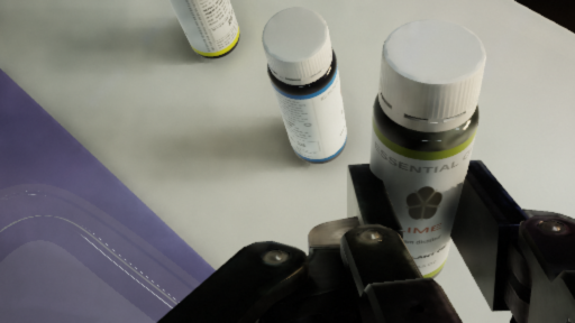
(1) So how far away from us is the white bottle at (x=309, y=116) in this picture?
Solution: 226 millimeters.
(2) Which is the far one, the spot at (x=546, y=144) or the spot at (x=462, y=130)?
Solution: The spot at (x=546, y=144).
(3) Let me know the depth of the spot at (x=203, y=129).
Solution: 282 millimeters.
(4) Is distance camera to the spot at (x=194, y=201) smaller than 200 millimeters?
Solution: No.
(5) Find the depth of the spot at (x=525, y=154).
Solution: 257 millimeters.
